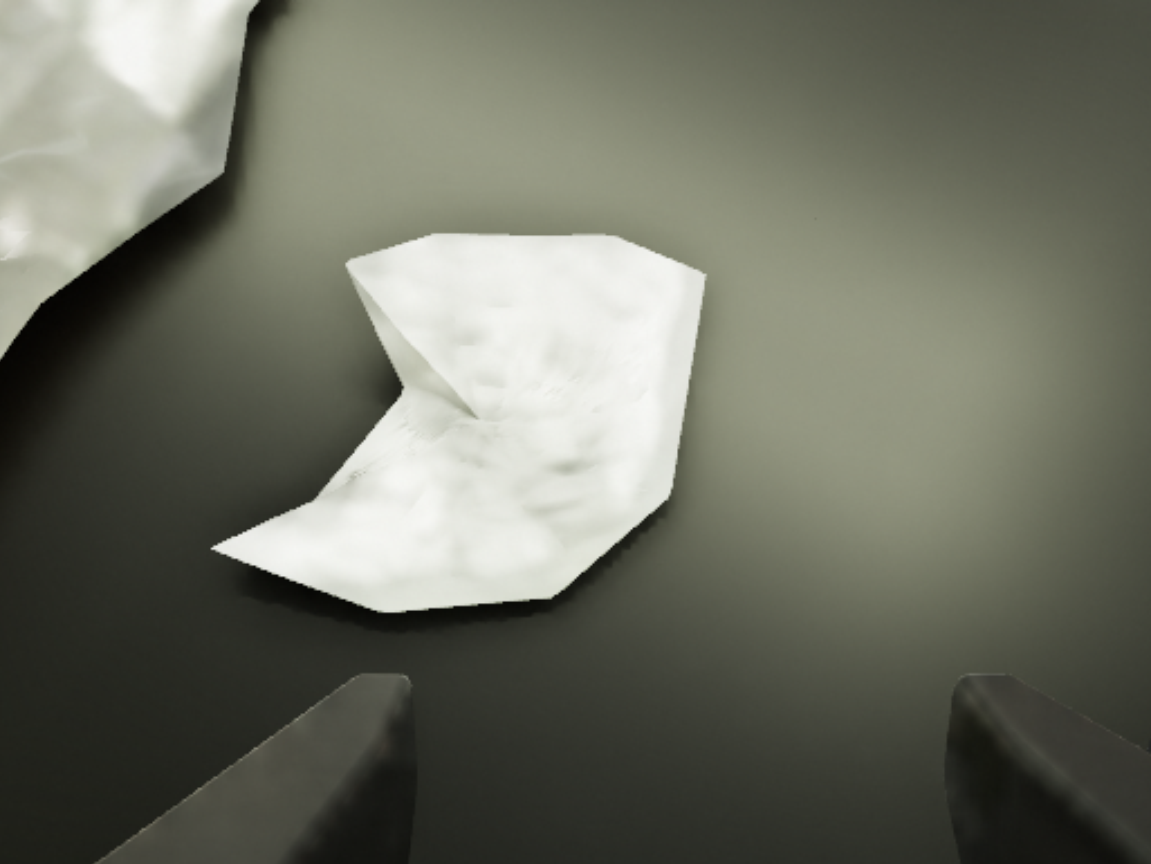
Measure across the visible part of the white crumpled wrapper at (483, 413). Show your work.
True size ~ 6.9 cm
Endpoints: (405, 610), (554, 235)
Size in the image = sqrt((554 - 405)**2 + (610 - 235)**2) = 404 px
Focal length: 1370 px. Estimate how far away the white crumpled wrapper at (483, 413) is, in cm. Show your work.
Distance = focal length * true size / size in the image = 1370 * 6.9 / 404 = 23.4 cm
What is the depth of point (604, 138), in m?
0.249
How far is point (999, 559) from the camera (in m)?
0.234
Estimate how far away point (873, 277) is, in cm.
24.3
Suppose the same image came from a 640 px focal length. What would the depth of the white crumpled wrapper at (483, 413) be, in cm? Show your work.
Distance = focal length * true size / size in the image = 640 * 6.9 / 404 = 10.9 cm
